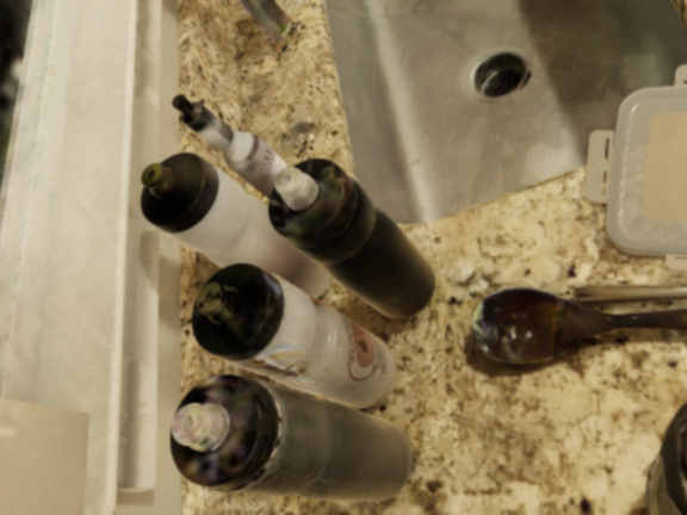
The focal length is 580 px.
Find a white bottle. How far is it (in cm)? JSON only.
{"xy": [313, 366], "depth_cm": 44.2}
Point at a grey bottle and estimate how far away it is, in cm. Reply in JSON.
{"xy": [328, 470], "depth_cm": 40.2}
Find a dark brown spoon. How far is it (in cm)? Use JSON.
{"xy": [501, 333], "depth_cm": 52.8}
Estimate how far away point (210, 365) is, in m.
0.55
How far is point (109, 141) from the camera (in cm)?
55.5
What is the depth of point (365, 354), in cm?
50.1
